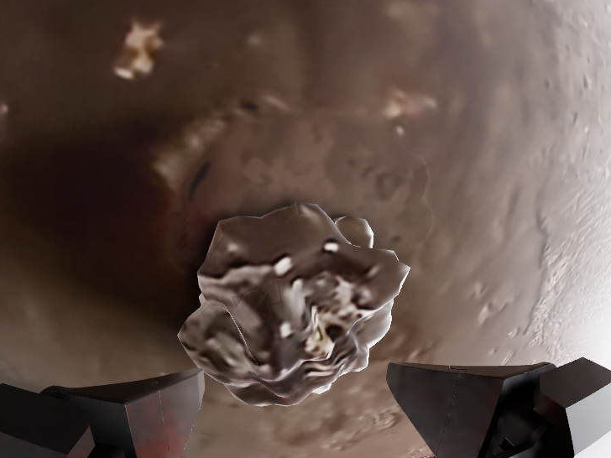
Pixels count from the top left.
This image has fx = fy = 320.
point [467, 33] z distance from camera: 0.113 metres
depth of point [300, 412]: 0.215 metres
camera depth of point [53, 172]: 0.112 metres
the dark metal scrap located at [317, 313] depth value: 0.141 metres
